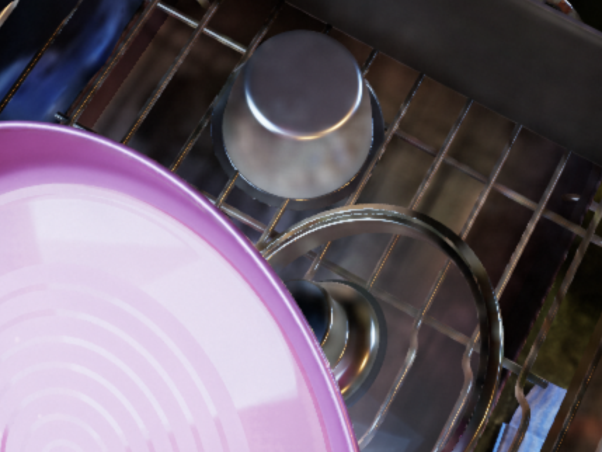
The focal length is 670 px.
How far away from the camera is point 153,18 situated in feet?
1.38

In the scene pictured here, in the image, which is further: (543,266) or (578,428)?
(543,266)

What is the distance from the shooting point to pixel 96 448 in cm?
17.4

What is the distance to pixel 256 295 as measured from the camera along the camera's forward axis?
6.11 inches

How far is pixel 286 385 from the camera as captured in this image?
0.501 feet

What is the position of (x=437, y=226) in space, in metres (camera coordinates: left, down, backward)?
(-0.060, 0.000, -0.297)

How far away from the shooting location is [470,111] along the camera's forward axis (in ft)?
1.39

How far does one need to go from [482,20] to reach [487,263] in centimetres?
15.0

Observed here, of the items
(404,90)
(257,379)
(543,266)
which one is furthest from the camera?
(404,90)

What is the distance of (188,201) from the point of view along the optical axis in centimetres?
15.8

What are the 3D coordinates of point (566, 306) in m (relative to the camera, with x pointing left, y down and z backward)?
(-0.161, 0.049, -0.406)

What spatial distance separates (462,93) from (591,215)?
0.399ft

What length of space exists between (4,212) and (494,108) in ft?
0.91

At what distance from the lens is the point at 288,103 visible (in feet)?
1.04

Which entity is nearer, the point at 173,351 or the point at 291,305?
the point at 291,305

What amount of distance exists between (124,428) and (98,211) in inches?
2.22

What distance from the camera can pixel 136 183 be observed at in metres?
0.17

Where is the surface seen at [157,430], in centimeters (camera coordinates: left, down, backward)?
(3.6, 5.1, -16.6)

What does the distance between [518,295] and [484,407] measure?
16.2 cm

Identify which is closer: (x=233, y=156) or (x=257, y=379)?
(x=257, y=379)

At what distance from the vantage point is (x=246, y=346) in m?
0.16

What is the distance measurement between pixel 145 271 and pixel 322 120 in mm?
168

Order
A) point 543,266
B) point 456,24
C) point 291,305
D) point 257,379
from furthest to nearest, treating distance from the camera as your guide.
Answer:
point 543,266, point 456,24, point 257,379, point 291,305
